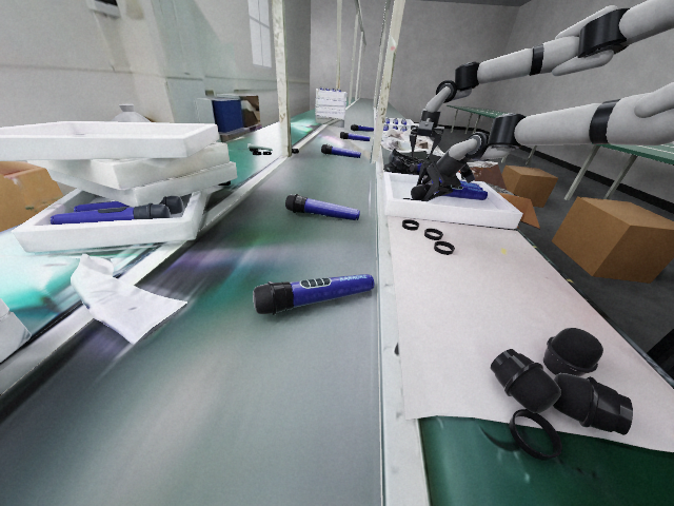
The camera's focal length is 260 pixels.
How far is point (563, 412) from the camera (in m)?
0.29
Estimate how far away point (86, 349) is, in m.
0.34
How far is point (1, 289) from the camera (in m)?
0.41
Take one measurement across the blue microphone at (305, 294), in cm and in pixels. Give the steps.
Physical span ~ 19.4 cm
Opposite edges: (252, 299), (370, 290)
Apparent span = sqrt((370 - 252)**2 + (299 - 290)**2) = 118 px
